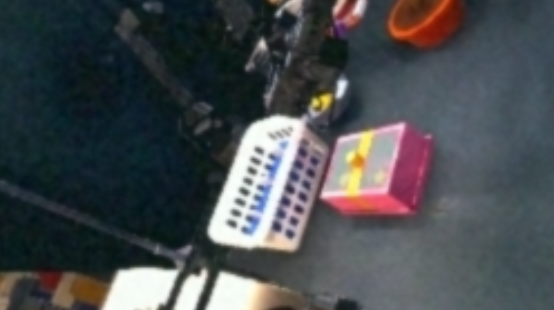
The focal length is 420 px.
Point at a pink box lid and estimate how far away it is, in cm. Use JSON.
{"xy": [389, 159], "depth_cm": 60.5}
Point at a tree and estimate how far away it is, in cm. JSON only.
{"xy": [421, 12], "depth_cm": 70.1}
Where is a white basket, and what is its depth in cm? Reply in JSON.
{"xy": [295, 137], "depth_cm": 75.4}
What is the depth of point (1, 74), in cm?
95.2
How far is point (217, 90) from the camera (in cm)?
122.5
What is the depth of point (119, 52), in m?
1.122
